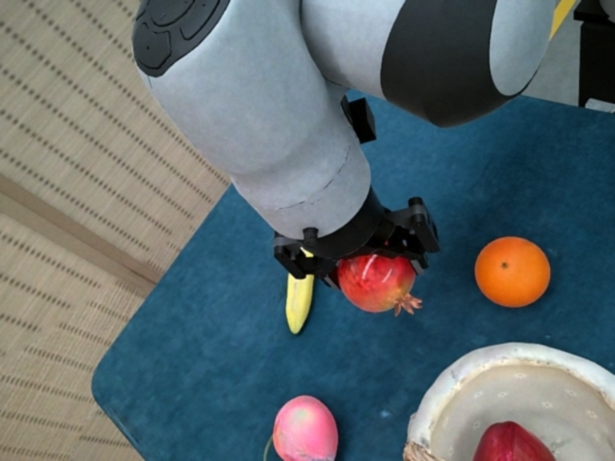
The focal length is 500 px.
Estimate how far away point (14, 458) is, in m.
1.064
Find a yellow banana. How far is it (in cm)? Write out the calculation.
Location: (295, 322)
Edge pixels: (286, 302), (310, 304)
Apparent size = sqrt((310 - 286)^2 + (304 - 302)^2) = 24 px
Actual size: about 3.2 cm
Distance = focal length * actual size / apparent size = 500 * 3.2 / 24 = 66.7 cm
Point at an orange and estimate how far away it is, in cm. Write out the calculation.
Location: (507, 284)
Edge pixels: (512, 236), (512, 307)
Apparent size = 307 - 236 = 71 px
Actual size: about 7.7 cm
Distance = focal length * actual size / apparent size = 500 * 7.7 / 71 = 54.2 cm
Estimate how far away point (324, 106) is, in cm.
29.4
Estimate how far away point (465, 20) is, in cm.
22.0
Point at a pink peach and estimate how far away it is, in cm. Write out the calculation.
Location: (301, 434)
Edge pixels: (273, 428), (336, 428)
Apparent size = 336 - 273 = 63 px
Actual size: about 7.0 cm
Distance = focal length * actual size / apparent size = 500 * 7.0 / 63 = 55.6 cm
